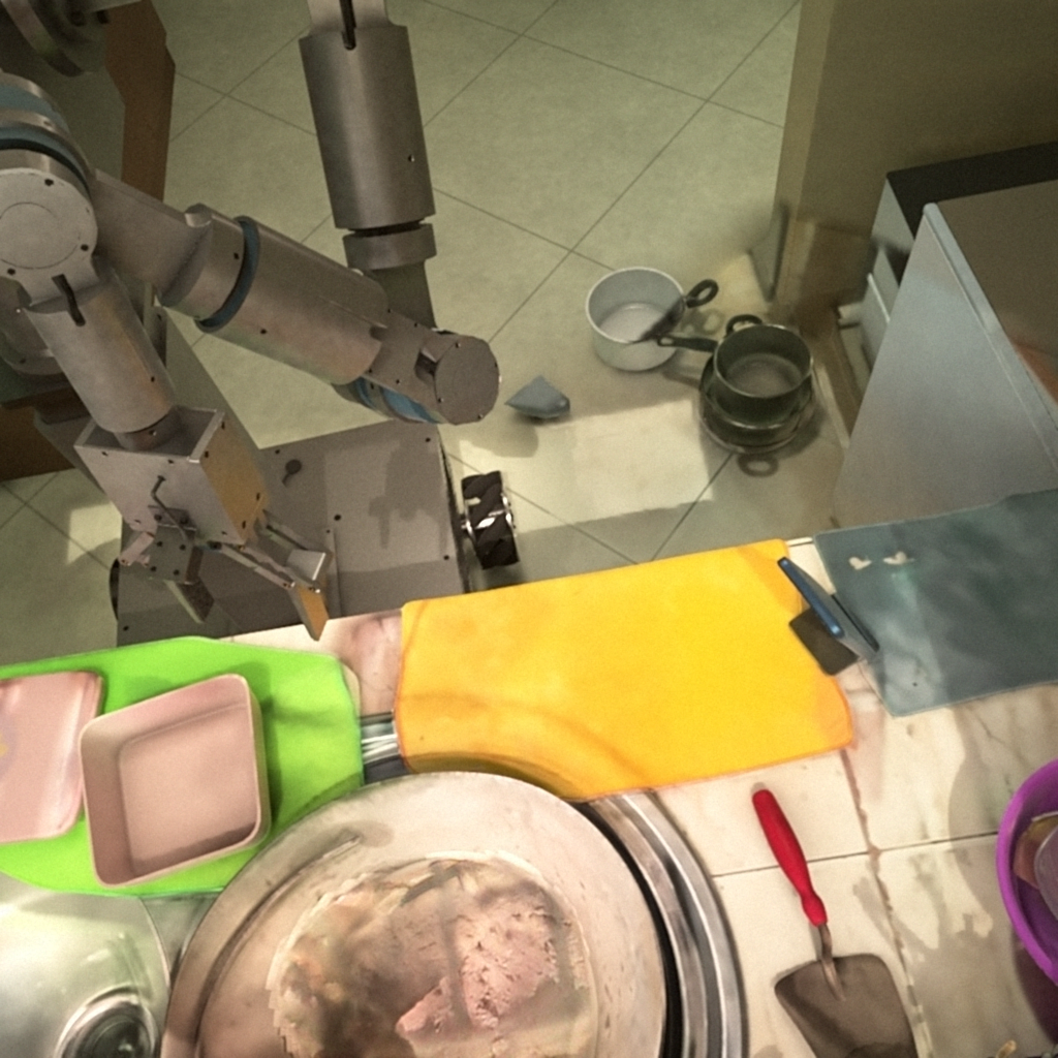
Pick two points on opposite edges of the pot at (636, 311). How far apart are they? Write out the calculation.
True size ~ 21.7 cm
Opposite edges: (638, 369), (657, 269)
Size in pixels = sqrt((657 - 638)**2 + (369 - 269)**2) = 102 px
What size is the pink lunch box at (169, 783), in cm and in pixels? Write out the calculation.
True size ~ 14.3 cm
Opposite edges: (85, 812), (264, 752)
Size in pixels = sqrt((264 - 85)**2 + (812 - 752)**2) = 189 px
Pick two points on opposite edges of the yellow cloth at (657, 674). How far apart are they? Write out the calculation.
True size ~ 34.6 cm
Opposite edges: (393, 720), (804, 650)
Size in pixels = sqrt((804 - 393)**2 + (720 - 650)**2) = 417 px
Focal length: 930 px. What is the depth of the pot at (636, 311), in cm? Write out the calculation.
Distance from the camera = focal length * true size / size in pixels = 930 * 21.7 / 102 = 197.9 cm
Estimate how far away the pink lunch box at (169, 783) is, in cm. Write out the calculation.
Distance from the camera = focal length * true size / size in pixels = 930 * 14.3 / 189 = 70.4 cm
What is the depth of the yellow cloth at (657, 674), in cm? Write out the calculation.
Distance from the camera = focal length * true size / size in pixels = 930 * 34.6 / 417 = 77.2 cm
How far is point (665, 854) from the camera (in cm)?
70.1
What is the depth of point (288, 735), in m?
0.774
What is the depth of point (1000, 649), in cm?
74.8
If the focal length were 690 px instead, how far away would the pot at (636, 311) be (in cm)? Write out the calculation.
Distance from the camera = focal length * true size / size in pixels = 690 * 21.7 / 102 = 146.8 cm
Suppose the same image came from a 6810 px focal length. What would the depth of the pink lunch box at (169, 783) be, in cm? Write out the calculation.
Distance from the camera = focal length * true size / size in pixels = 6810 * 14.3 / 189 = 515.3 cm
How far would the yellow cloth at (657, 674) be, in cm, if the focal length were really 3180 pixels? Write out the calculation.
Distance from the camera = focal length * true size / size in pixels = 3180 * 34.6 / 417 = 263.9 cm
